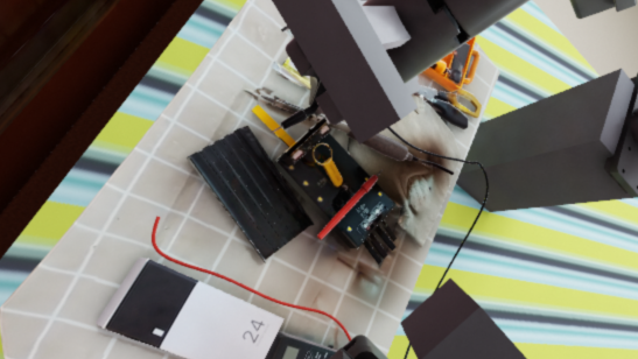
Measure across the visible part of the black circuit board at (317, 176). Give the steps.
True size ≈ 7.2 cm
Endpoints: (299, 193), (346, 150)
Apparent size = √((346 − 299)² + (193 − 150)²) = 64 px
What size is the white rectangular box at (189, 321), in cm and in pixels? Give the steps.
True size ≈ 13.7 cm
Endpoints: (117, 289), (265, 355)
Apparent size = √((265 − 117)² + (355 − 289)²) = 162 px
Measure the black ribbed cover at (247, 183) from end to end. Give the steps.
True size ≈ 12.4 cm
Endpoints: (216, 141), (290, 240)
Apparent size = √((290 − 216)² + (240 − 141)²) = 124 px
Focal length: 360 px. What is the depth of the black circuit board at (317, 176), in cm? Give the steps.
Distance from the camera = focal length × true size ÷ apparent size = 360 × 7.2 ÷ 64 = 40.5 cm
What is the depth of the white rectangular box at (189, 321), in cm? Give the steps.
Distance from the camera = focal length × true size ÷ apparent size = 360 × 13.7 ÷ 162 = 30.4 cm
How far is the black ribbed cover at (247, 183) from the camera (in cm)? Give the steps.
Distance from the camera = focal length × true size ÷ apparent size = 360 × 12.4 ÷ 124 = 36.0 cm
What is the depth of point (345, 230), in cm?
39.7
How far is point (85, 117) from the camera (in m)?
0.627
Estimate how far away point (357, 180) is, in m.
0.410
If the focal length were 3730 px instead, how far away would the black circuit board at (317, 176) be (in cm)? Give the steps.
Distance from the camera = focal length × true size ÷ apparent size = 3730 × 7.2 ÷ 64 = 419.6 cm
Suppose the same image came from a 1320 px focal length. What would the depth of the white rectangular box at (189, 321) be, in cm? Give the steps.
Distance from the camera = focal length × true size ÷ apparent size = 1320 × 13.7 ÷ 162 = 111.6 cm
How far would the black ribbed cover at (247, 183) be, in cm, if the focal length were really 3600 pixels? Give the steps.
Distance from the camera = focal length × true size ÷ apparent size = 3600 × 12.4 ÷ 124 = 360.0 cm
